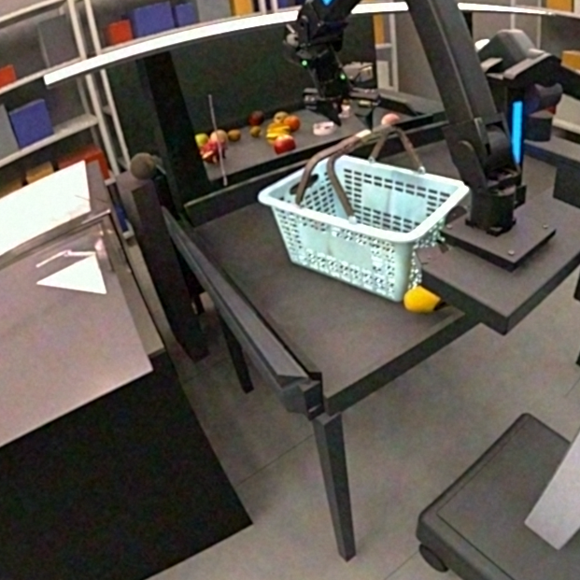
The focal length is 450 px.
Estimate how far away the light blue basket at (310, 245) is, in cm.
108.3
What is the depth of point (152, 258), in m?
1.661
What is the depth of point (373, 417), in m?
1.705
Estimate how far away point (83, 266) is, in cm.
113.5
